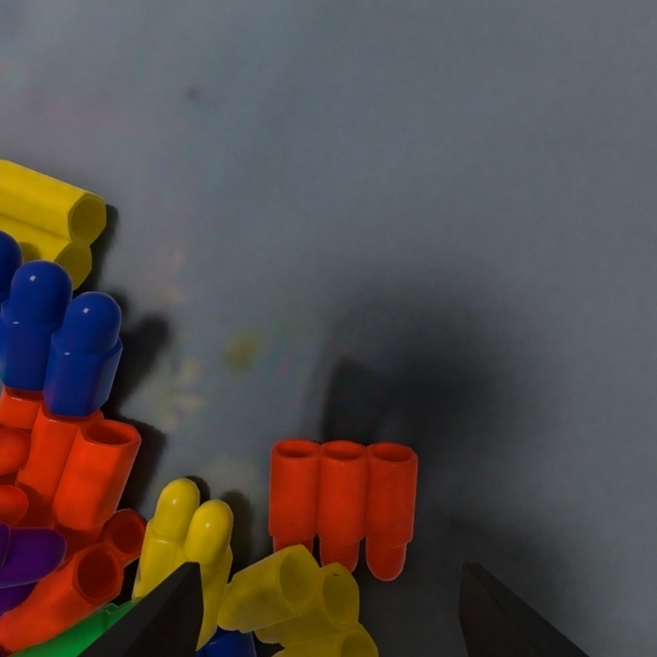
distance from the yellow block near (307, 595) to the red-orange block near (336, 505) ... 2.3cm
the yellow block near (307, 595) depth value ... 9.2cm
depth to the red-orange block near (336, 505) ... 9.7cm
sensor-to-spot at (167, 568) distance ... 10.0cm
